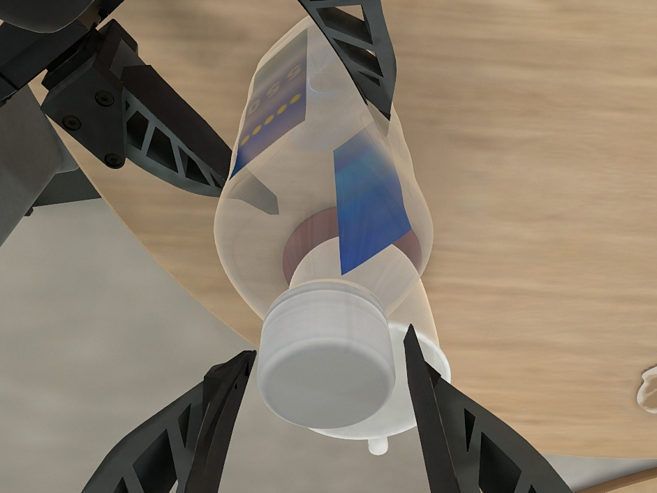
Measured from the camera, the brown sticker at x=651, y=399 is 0.48 meters away.
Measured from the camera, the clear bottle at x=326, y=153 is 0.16 meters away.
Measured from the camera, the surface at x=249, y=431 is 1.77 meters away.
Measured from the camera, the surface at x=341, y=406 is 0.14 meters away.
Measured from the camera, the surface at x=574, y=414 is 0.49 meters away.
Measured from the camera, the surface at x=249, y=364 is 0.14 meters away.
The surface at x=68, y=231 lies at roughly 1.33 meters from the camera.
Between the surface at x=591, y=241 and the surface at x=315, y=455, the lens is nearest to the surface at x=591, y=241.
